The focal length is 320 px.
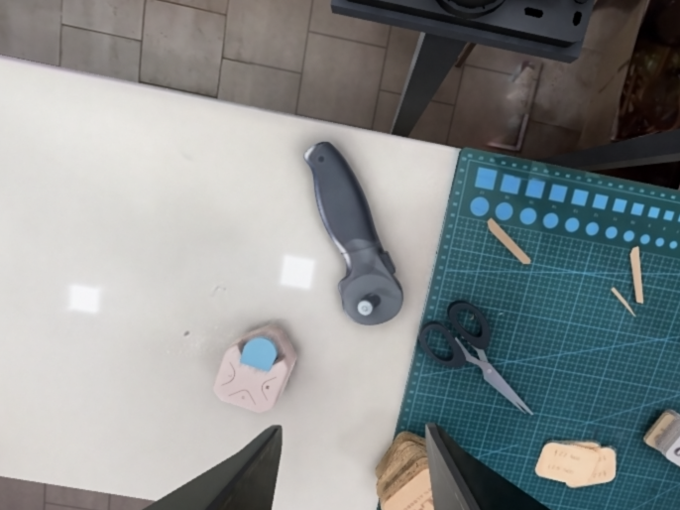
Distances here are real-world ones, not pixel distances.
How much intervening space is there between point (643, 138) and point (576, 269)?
0.494m

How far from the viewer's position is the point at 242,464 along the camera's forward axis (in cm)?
11.5

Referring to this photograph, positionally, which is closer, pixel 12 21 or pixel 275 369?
pixel 275 369

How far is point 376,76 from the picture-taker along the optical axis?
1229 millimetres

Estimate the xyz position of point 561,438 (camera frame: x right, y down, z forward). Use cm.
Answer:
(23.3, 18.9, 31.4)

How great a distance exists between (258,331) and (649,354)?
1.252ft

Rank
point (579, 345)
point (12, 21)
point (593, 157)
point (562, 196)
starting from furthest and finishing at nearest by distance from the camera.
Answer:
point (12, 21) > point (593, 157) > point (579, 345) > point (562, 196)

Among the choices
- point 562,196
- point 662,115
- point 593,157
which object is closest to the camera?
point 562,196

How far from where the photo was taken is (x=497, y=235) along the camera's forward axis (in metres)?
0.283

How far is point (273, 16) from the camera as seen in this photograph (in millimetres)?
1232

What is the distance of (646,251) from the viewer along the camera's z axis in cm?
27.3

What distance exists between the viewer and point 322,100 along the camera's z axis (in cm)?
126.6

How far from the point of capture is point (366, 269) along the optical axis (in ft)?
0.946

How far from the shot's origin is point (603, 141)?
46.25 inches

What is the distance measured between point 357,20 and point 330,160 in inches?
48.45

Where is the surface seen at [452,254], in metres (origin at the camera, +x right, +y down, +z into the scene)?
(0.110, -0.001, 0.293)

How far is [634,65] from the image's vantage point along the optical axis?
42.71 inches

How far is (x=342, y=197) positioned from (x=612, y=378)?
1.052ft

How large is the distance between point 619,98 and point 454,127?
64.9cm

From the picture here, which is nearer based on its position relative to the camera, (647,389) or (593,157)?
(647,389)

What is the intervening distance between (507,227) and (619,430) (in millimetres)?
246

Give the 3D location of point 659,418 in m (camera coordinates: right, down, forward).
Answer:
(0.320, 0.161, 0.290)
